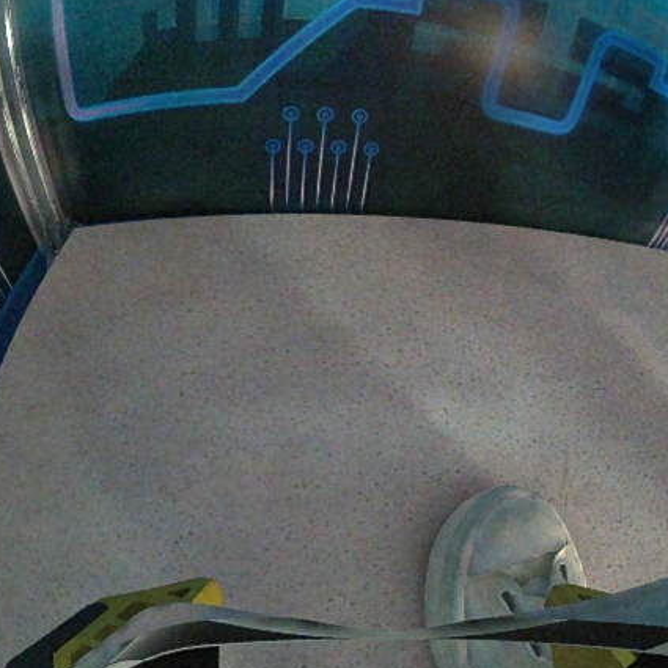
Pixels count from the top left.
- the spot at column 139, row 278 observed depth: 33.9 centimetres
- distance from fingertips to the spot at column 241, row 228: 41.1 centimetres
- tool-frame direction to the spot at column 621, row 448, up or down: down
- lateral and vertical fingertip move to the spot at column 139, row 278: left: 25.7 centimetres, then up: 5.9 centimetres
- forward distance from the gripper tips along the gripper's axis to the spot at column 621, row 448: 19.1 centimetres
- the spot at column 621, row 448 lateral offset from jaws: right: 21.4 centimetres
